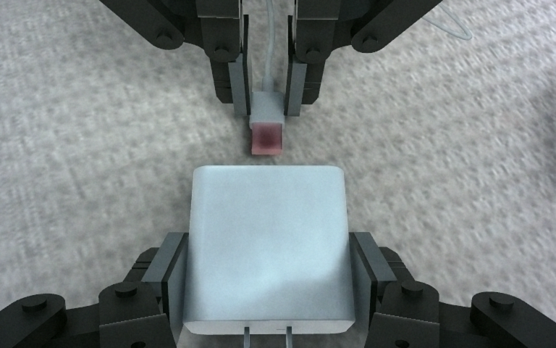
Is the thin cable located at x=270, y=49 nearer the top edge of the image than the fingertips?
Yes.

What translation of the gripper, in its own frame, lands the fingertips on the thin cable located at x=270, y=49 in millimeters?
Right: 1mm / up: 66mm / forward: 81mm.

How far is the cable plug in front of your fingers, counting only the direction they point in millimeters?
About 54mm.

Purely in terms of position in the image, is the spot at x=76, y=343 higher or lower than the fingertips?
Lower.

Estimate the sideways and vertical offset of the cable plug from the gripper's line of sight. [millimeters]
Right: 1mm / up: 36mm.

